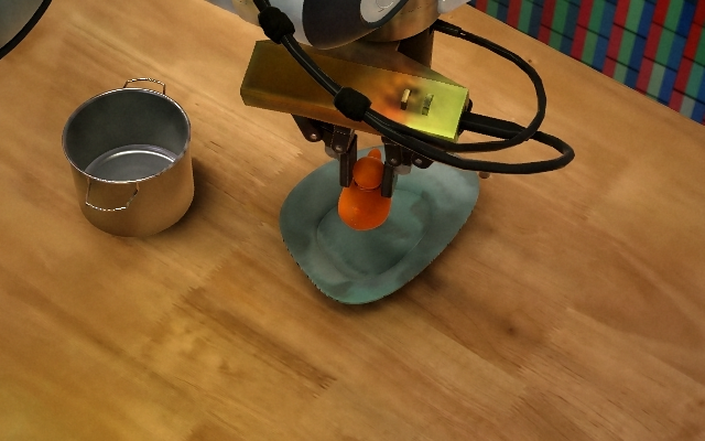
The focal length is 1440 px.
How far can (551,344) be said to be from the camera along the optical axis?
1.039 metres

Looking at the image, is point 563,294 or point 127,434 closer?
point 127,434

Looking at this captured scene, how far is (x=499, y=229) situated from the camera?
110.5 cm

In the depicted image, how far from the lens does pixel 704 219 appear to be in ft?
3.652

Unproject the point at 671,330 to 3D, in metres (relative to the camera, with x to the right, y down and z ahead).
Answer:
(0.232, 0.080, 1.048)

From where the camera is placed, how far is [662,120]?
117.9cm

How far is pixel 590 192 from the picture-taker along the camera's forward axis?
44.48 inches

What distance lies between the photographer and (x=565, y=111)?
118.4 cm

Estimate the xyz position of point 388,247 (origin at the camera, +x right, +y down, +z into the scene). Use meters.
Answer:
(0.027, 0.020, 1.089)

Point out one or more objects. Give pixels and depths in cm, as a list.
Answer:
- orange duck toy (361, 203): 104.4 cm
- silver metal container (154, 184): 105.7 cm

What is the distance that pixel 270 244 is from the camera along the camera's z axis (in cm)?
109.5

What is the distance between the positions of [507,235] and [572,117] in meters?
0.138

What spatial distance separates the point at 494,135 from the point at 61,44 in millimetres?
515

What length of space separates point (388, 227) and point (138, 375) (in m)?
0.223

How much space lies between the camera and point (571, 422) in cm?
99.8

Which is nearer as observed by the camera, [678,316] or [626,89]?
[678,316]

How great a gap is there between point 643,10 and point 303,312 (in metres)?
0.582

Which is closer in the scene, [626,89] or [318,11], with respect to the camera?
[318,11]
